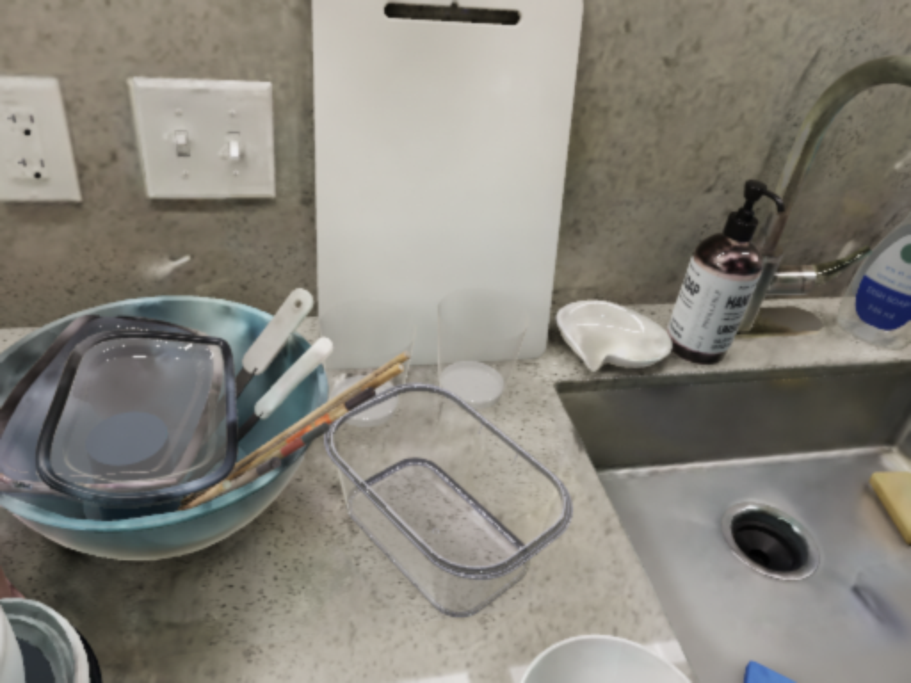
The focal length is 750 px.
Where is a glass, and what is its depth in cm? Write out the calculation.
Position in the image: (484, 349)
Edge pixels: (483, 288), (483, 408)
Apparent size = 408 − 288 = 120 px
Real size ≈ 12.3 cm
Distance = focal length × real size ÷ apparent size = 750 × 12.3 ÷ 120 = 76.9 cm
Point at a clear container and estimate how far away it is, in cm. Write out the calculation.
Position in the image: (465, 541)
Edge pixels: (377, 546), (501, 430)
Apparent size = √((501 − 377)² + (546 − 430)²) = 170 px
Real size ≈ 13.7 cm
Distance = focal length × real size ÷ apparent size = 750 × 13.7 ÷ 170 = 60.4 cm
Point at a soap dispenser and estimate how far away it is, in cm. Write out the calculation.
Position in the image: (703, 299)
Edge pixels: (686, 360), (761, 181)
Apparent size = √((761 − 686)² + (360 − 181)²) = 194 px
Real size ≈ 21.4 cm
Distance = focal length × real size ÷ apparent size = 750 × 21.4 ÷ 194 = 82.7 cm
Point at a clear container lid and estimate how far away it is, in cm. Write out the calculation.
Position in the image: (161, 425)
Edge pixels: (44, 418), (236, 418)
Apparent size = 236 − 44 = 192 px
Real size ≈ 12.9 cm
Distance = focal length × real size ÷ apparent size = 750 × 12.9 ÷ 192 = 50.4 cm
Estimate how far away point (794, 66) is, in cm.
79.9
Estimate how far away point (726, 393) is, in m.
0.891
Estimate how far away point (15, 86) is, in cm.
64.4
